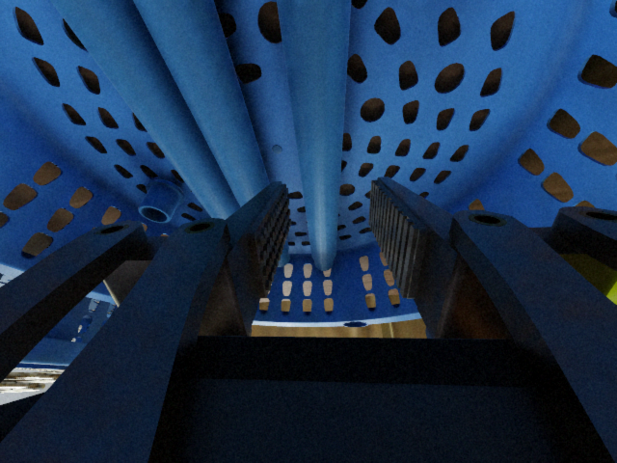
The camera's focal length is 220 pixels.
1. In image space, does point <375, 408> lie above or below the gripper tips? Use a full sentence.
Point <375, 408> appears below the gripper tips in the image.
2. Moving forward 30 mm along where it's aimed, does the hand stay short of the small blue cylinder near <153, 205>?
no
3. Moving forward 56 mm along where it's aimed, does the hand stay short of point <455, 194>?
no
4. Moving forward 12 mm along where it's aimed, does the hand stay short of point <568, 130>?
yes
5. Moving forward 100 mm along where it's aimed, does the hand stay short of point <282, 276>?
no
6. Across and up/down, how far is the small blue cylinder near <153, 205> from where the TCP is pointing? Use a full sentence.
To point right at the small blue cylinder near <153, 205>, I need to shift 101 mm left and 8 mm down.
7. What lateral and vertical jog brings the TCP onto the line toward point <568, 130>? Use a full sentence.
For the TCP to aim directly at point <568, 130>, the required in-plane correction is 118 mm right and 32 mm up.
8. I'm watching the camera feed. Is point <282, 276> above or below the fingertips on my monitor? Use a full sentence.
Point <282, 276> appears below the fingertips in the image.
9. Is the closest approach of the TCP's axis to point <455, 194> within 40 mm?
no
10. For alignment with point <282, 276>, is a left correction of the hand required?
yes
